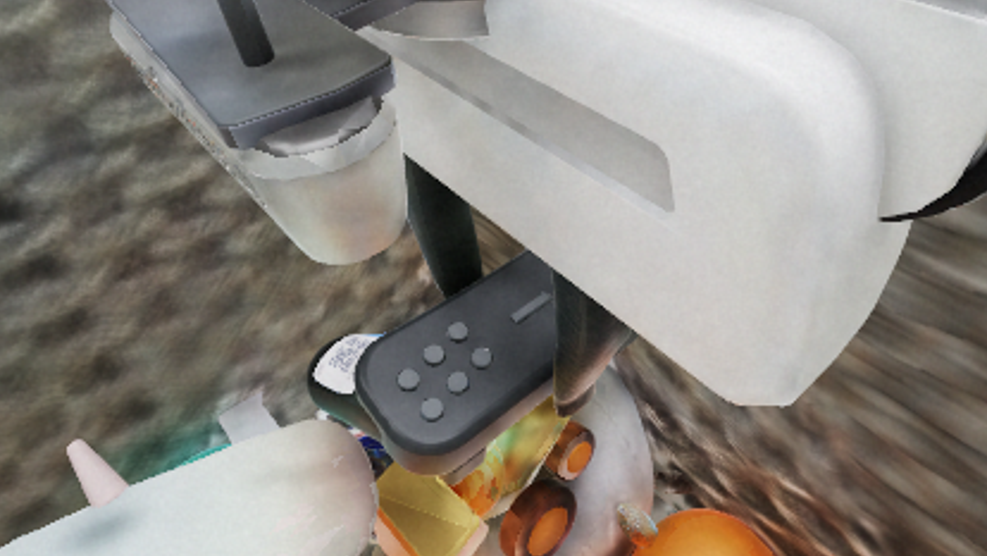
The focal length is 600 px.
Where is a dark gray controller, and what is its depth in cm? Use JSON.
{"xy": [449, 406], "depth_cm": 20.9}
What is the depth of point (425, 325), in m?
0.231
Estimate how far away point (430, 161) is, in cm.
17.0
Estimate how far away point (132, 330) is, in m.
0.289
